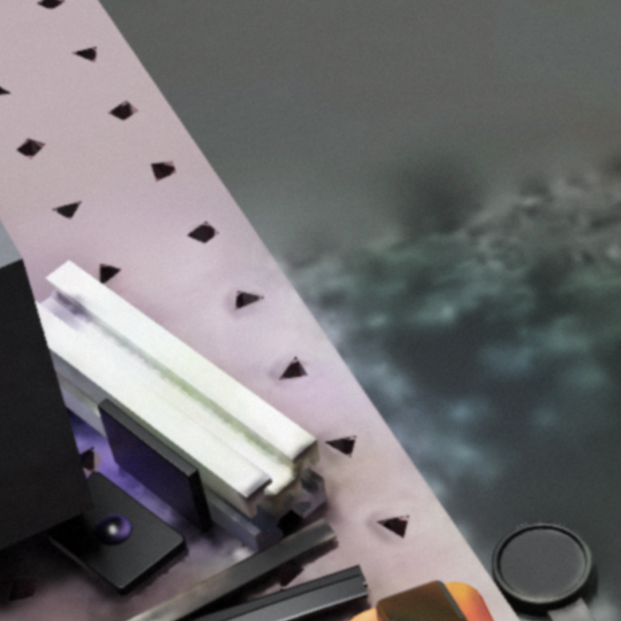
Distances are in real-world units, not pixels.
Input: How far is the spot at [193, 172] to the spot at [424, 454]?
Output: Roughly 99mm in a straight line.
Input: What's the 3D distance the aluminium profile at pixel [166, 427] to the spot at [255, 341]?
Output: 49mm
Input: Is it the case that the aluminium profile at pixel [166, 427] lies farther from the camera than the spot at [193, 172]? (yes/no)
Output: No
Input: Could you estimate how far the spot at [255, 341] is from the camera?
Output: Around 535mm.
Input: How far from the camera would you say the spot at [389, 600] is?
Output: About 456mm.
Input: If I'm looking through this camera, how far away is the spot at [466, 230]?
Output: 569mm.
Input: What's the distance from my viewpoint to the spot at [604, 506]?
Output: 508mm from the camera.
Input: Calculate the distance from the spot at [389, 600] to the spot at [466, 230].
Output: Somewhere around 137mm.
